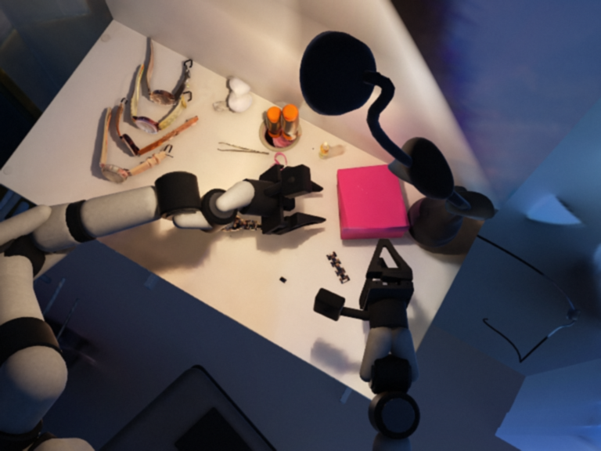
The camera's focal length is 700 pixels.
farther of the dark strap watch at 155,96 and the black desk lamp at 337,65: The dark strap watch
range to the pink gift box lid at 372,206: 1.14 m
estimated 3D distance, the black desk lamp at 337,65 to the pink gift box lid at 372,206: 0.45 m
deeper of the spot at pixel 137,423 and the beige strap watch at 116,175: The spot at pixel 137,423
depth to the spot at pixel 337,313: 1.03 m
